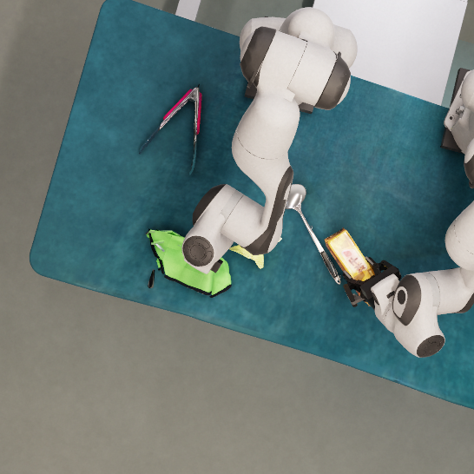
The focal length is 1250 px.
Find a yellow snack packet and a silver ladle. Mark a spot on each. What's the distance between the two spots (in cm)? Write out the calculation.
Yellow snack packet: at (339, 240), depth ≈ 296.0 cm
Silver ladle: at (294, 196), depth ≈ 304.0 cm
Difference in the image plane ≈ 14.9 cm
Depth difference = 304.0 - 296.0 = 8.0 cm
Total distance = √(difference in the image plane² + depth difference²) = √(14.9² + 8.0²) = 16.9 cm
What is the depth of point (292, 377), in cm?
371.0
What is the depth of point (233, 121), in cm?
305.5
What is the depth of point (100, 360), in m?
3.670
